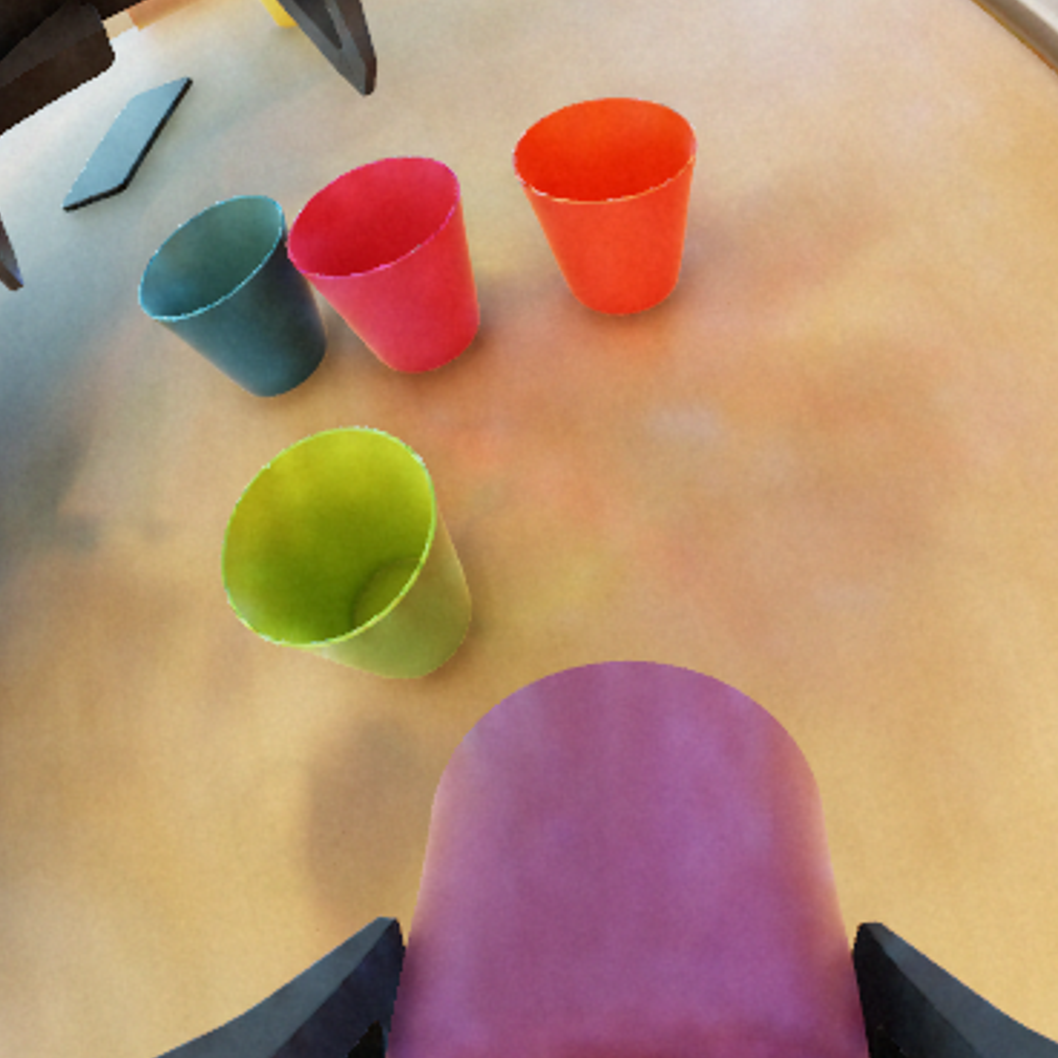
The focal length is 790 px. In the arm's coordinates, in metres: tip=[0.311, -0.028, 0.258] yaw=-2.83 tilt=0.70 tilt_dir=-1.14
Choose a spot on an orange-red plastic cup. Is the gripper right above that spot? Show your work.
Orange-red plastic cup: at (579, 196)
Where the gripper would land: (672, 913)
Offset right in the picture: about -0.038 m
Offset up in the picture: about 0.310 m
Picture right, in the arm's axes = (cos(yaw), sin(yaw)) = (cos(-2.83), sin(-2.83)) = (-0.952, -0.307)
Picture up, in the arm's axes = (-sin(yaw), cos(yaw)) = (0.307, -0.952)
Move = offset right * picture right + offset up * picture up = -0.038 * (-0.952, -0.307) + 0.310 * (0.307, -0.952) = (0.131, -0.283) m
New position = tip + move = (0.311, -0.028) + (0.131, -0.283) = (0.442, -0.311) m
Distance to move = sqrt(0.131^2 + (-0.283)^2) = 0.312 m
Lined up (within 0.02 m)? 0.312 >= 0.02, so no
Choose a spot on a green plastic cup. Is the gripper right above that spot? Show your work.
Green plastic cup: at (357, 533)
Where the gripper would land: (672, 913)
Offset right in the picture: about -0.120 m
Offset up in the picture: about 0.137 m
Picture right, in the arm's axes = (cos(yaw), sin(yaw)) = (cos(-2.83), sin(-2.83)) = (-0.952, -0.307)
Picture up, in the arm's axes = (-sin(yaw), cos(yaw)) = (0.307, -0.952)
Move = offset right * picture right + offset up * picture up = -0.120 * (-0.952, -0.307) + 0.137 * (0.307, -0.952) = (0.156, -0.094) m
New position = tip + move = (0.311, -0.028) + (0.156, -0.094) = (0.467, -0.122) m
Distance to move = sqrt(0.156^2 + (-0.094)^2) = 0.182 m
Lined up (within 0.02 m)? 0.182 >= 0.02, so no
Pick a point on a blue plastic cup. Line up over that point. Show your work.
Blue plastic cup: at (217, 257)
Where the gripper would land: (672, 913)
Offset right in the picture: about -0.215 m
Offset up in the picture: about 0.284 m
Picture right, in the arm's axes = (cos(yaw), sin(yaw)) = (cos(-2.83), sin(-2.83)) = (-0.952, -0.307)
Picture up, in the arm's axes = (-sin(yaw), cos(yaw)) = (0.307, -0.952)
Move = offset right * picture right + offset up * picture up = -0.215 * (-0.952, -0.307) + 0.284 * (0.307, -0.952) = (0.292, -0.204) m
New position = tip + move = (0.311, -0.028) + (0.292, -0.204) = (0.603, -0.232) m
Distance to move = sqrt(0.292^2 + (-0.204)^2) = 0.356 m
Already lined up (within 0.02 m)? 0.356 >= 0.02, so no
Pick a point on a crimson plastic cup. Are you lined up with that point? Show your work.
Crimson plastic cup: at (403, 214)
Where the gripper would land: (672, 913)
Offset right in the picture: about -0.117 m
Offset up in the picture: about 0.293 m
Picture right, in the arm's axes = (cos(yaw), sin(yaw)) = (cos(-2.83), sin(-2.83)) = (-0.952, -0.307)
Picture up, in the arm's axes = (-sin(yaw), cos(yaw)) = (0.307, -0.952)
Move = offset right * picture right + offset up * picture up = -0.117 * (-0.952, -0.307) + 0.293 * (0.307, -0.952) = (0.201, -0.243) m
New position = tip + move = (0.311, -0.028) + (0.201, -0.243) = (0.512, -0.271) m
Distance to move = sqrt(0.201^2 + (-0.243)^2) = 0.315 m
Lined up (within 0.02 m)? 0.315 >= 0.02, so no
